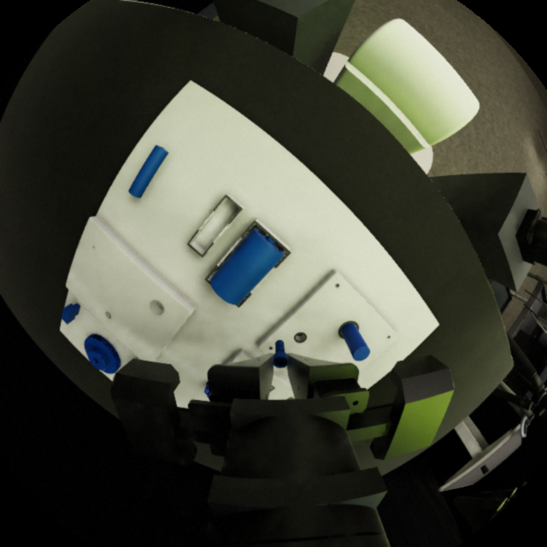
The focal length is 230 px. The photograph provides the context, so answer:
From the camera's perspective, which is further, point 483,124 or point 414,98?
point 483,124

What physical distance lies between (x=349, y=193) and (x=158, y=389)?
0.204 m

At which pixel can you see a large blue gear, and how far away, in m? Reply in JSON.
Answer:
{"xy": [99, 350], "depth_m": 0.224}

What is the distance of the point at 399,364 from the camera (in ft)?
0.338

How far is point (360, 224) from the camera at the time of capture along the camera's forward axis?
191 millimetres

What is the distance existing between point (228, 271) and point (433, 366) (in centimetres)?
15.4

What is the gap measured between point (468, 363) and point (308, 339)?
30.6 cm

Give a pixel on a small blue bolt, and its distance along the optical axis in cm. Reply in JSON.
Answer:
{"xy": [280, 356], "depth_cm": 17.3}

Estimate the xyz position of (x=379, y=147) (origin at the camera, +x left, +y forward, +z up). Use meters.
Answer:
(-0.099, 0.175, 0.119)

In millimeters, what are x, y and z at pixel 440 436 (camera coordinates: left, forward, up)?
(-392, 330, -382)

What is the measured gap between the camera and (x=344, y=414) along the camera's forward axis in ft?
0.250

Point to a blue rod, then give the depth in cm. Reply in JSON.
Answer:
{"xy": [155, 155], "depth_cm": 15.9}

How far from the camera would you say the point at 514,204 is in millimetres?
182

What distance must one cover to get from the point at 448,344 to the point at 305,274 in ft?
0.789

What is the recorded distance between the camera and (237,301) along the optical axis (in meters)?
0.184

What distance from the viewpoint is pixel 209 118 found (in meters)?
0.163

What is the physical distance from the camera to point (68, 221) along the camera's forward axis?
194 millimetres

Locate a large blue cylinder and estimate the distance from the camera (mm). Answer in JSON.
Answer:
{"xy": [261, 252], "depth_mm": 166}

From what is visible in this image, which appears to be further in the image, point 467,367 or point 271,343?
point 467,367

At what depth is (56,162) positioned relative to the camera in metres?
0.169

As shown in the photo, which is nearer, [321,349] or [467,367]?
[321,349]
